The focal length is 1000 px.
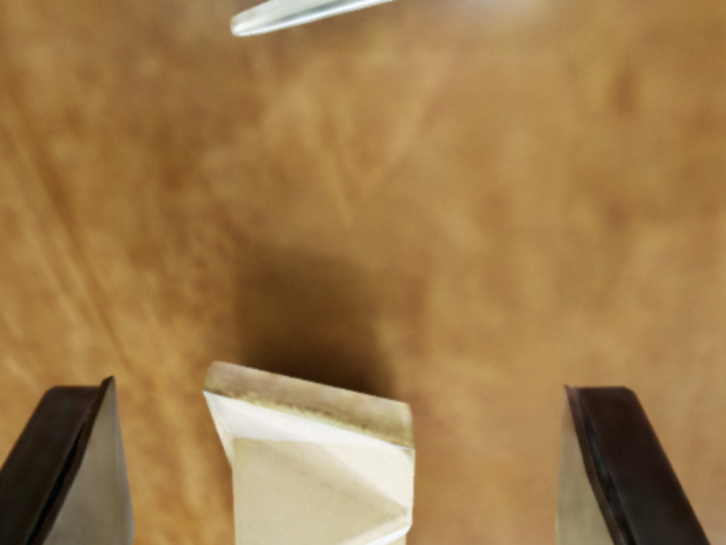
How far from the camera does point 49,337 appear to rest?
0.444ft

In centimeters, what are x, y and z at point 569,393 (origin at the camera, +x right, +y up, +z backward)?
(2.1, -1.2, -10.2)

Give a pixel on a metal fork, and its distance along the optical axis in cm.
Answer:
(293, 7), 9.8 cm

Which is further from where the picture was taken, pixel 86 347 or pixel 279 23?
pixel 86 347

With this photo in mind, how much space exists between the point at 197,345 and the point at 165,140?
0.032 meters

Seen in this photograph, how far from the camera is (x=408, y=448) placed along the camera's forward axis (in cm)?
11.4

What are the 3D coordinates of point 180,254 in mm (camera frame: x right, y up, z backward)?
(-23, 2, -127)

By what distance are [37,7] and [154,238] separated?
3.1 centimetres

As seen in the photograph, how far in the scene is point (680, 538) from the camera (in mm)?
82

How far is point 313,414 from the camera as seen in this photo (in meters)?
0.114

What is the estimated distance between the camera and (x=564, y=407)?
10.4 centimetres

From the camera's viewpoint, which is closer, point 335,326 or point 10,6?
point 10,6

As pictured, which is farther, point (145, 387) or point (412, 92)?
point (145, 387)

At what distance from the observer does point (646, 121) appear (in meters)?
0.115

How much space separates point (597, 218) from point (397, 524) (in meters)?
0.045

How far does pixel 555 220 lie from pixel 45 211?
0.063 m

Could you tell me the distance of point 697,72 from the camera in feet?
0.366

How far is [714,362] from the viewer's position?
13.8 cm

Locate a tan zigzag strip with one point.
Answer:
(313, 492)
